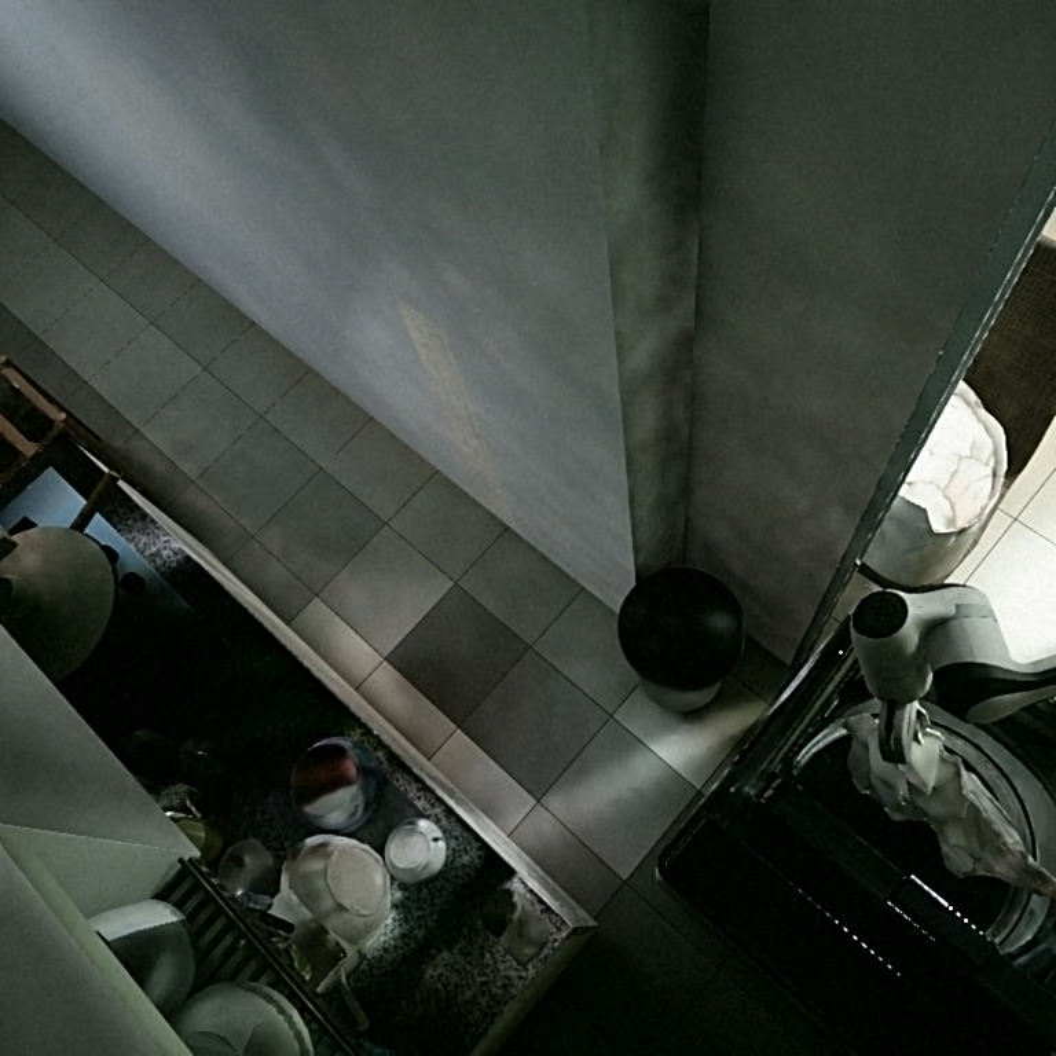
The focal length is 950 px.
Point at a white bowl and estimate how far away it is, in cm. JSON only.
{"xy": [407, 858], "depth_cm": 171.6}
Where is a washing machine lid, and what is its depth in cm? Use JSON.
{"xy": [975, 954], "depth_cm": 109.6}
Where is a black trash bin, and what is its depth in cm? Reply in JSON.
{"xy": [692, 633], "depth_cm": 218.5}
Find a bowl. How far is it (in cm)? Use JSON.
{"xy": [344, 789], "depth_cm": 176.4}
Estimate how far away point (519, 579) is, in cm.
278.8
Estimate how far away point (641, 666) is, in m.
2.201
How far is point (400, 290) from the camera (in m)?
1.864
